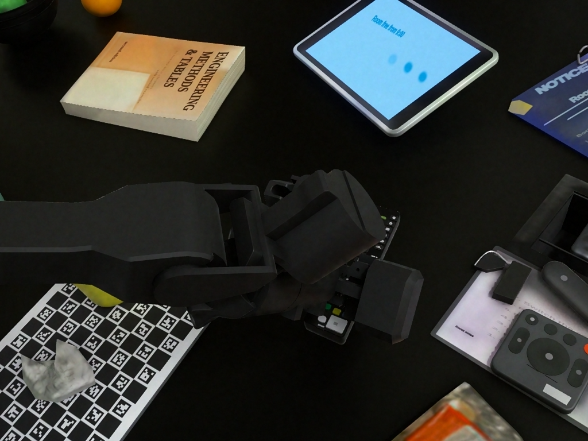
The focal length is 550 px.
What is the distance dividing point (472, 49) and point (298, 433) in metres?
0.558

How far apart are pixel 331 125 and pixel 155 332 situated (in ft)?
1.274

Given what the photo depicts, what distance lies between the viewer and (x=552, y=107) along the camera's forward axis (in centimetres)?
77.4

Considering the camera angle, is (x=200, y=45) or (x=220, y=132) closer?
(x=220, y=132)

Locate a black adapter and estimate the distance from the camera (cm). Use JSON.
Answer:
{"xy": [516, 272], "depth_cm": 60.3}

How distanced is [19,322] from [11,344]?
0.091ft

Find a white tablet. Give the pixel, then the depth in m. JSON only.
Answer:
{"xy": [405, 79], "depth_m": 0.775}

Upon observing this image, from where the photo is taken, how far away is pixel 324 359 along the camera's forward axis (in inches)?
22.85

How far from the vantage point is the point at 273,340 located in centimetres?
60.0

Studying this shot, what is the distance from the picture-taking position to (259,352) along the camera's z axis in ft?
1.945

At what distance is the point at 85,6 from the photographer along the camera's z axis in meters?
1.037

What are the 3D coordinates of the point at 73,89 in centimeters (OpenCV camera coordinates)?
(-35.2, -20.8, 87.7)

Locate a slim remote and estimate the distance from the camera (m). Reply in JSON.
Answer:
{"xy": [555, 277], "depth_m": 0.592}

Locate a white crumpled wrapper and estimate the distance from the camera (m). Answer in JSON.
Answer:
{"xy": [60, 387], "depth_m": 0.579}

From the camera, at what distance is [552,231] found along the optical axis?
69.5cm

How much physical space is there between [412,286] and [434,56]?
461 millimetres

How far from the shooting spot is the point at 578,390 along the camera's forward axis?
1.699ft

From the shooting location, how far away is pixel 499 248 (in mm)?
639

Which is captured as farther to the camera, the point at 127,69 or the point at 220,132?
the point at 127,69

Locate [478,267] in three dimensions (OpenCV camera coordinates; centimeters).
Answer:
(20.8, 5.3, 61.9)

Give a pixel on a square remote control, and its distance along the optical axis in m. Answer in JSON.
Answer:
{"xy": [549, 364], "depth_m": 0.535}

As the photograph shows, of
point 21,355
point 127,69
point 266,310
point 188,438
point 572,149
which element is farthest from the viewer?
point 127,69
